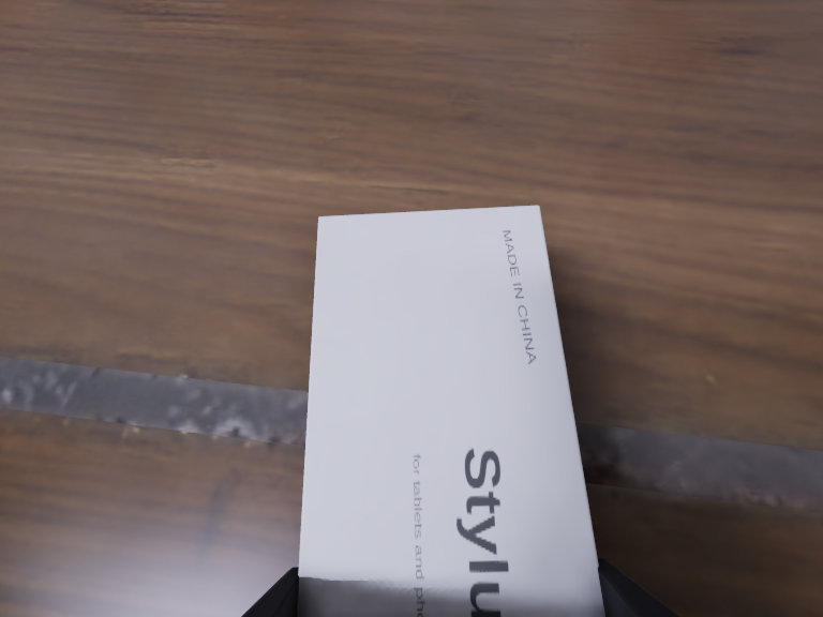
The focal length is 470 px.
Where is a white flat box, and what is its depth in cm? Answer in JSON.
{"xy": [487, 417], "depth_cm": 10.1}
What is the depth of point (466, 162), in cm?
18.8
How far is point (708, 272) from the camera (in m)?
0.164
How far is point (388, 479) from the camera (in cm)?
9.7
